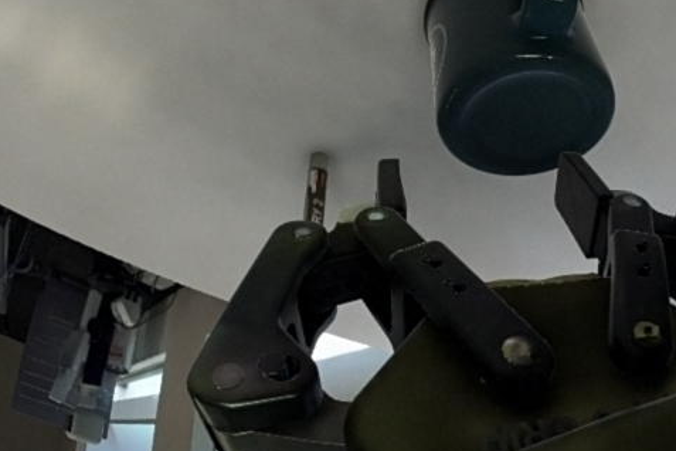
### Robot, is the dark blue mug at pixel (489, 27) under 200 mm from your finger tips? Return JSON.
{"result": true}

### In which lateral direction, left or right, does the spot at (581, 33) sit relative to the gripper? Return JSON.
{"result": "right"}

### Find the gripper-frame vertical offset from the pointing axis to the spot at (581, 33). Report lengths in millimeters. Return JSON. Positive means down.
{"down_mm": -43}

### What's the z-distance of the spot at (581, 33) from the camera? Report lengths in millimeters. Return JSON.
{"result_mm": 219}

